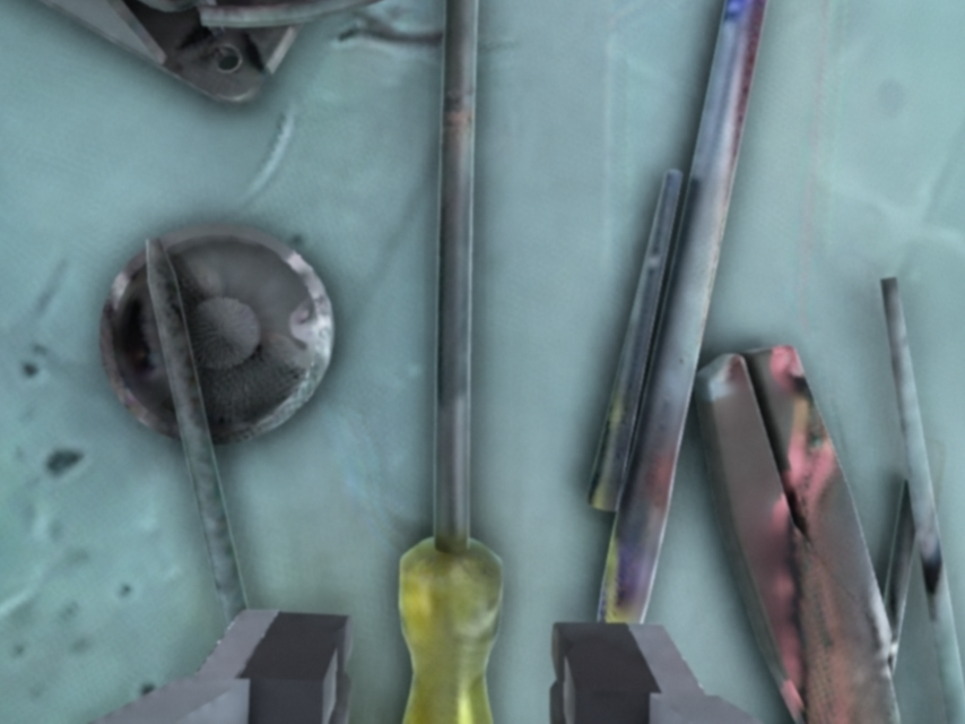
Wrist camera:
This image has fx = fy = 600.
Estimate the sideways and vertical offset of the long thin grey rod located at (915, 476) from the gripper's line of sight. Report lengths in cm.

Move the gripper 9.0 cm right and 1.7 cm up.

Estimate the gripper-frame move that brings the fingertips to the yellow screwdriver located at (467, 620). Report lengths in cm.

Move the gripper 0.2 cm right, 0.1 cm up and 0.9 cm forward.

In the wrist camera image, what side-to-side and up-down translation aligns the tool tip with the pliers located at (794, 511)? Report lengths in cm.

Jog 6.4 cm right and 1.1 cm up.

